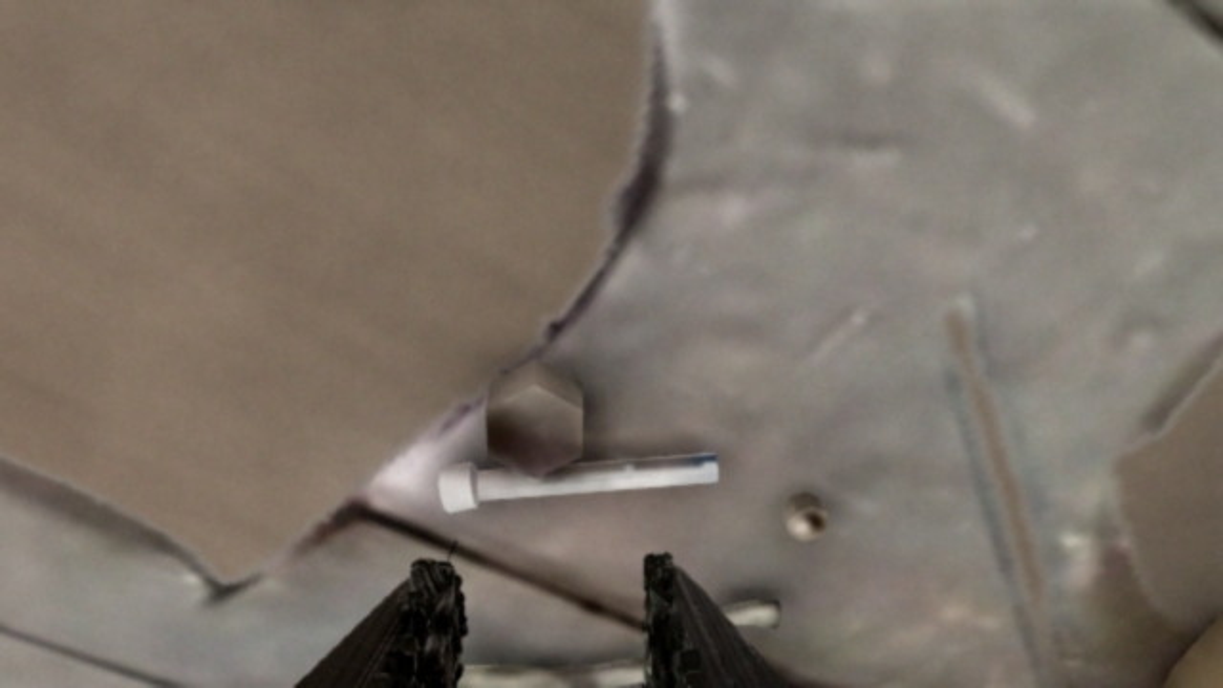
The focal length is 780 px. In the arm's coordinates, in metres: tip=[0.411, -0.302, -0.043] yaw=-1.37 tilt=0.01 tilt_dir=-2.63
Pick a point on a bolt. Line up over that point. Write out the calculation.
Bolt: at (660, 471)
Spot straight below the gripper: (556, 443)
Gap right in the image ≈ 0.019 m
Gap up in the image ≈ -0.009 m
Image right, in the arm's axes = (cos(yaw), sin(yaw)) = (cos(-1.37), sin(-1.37)) = (0.199, -0.980)
Image up, in the arm's axes = (-sin(yaw), cos(yaw)) = (0.980, 0.199)
Move = gap right × image right + gap up × image up = 0.019 × (0.199, -0.980) + (-0.009) × (0.980, 0.199) = (-0.005, -0.020) m
Target = tip + move = (0.411, -0.302) + (-0.005, -0.020) = (0.406, -0.322) m
Length of the move = √((-0.005)² + (-0.020)²) = 0.021 m
Lined up already (within 0.02 m)? 0.021 ≥ 0.02, so no
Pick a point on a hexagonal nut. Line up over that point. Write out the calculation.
Hexagonal nut: at (543, 417)
Spot straight below the gripper: (556, 443)
Gap right in the image ≈ -0.002 m
Gap up in the image ≈ 0.005 m
Image right, in the arm's axes = (cos(yaw), sin(yaw)) = (cos(-1.37), sin(-1.37)) = (0.199, -0.980)
Image up, in the arm's axes = (-sin(yaw), cos(yaw)) = (0.980, 0.199)
Move = gap right × image right + gap up × image up = -0.002 × (0.199, -0.980) + 0.005 × (0.980, 0.199) = (0.005, 0.003) m
Target = tip + move = (0.411, -0.302) + (0.005, 0.003) = (0.416, -0.299) m
Length of the move = √(0.005² + 0.003²) = 0.006 m
Lined up already (within 0.02 m)? 0.006 < 0.02, so yes
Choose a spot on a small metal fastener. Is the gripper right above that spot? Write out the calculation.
Small metal fastener: at (811, 509)
Spot straight below the gripper: (556, 443)
Gap right in the image ≈ 0.047 m
Gap up in the image ≈ -0.017 m
Image right, in the arm's axes = (cos(yaw), sin(yaw)) = (cos(-1.37), sin(-1.37)) = (0.199, -0.980)
Image up, in the arm's axes = (-sin(yaw), cos(yaw)) = (0.980, 0.199)
Move = gap right × image right + gap up × image up = 0.047 × (0.199, -0.980) + (-0.017) × (0.980, 0.199) = (-0.007, -0.049) m
Target = tip + move = (0.411, -0.302) + (-0.007, -0.049) = (0.404, -0.351) m
Length of the move = √((-0.007)² + (-0.049)²) = 0.049 m
Lined up (within 0.02 m)? 0.049 ≥ 0.02, so no
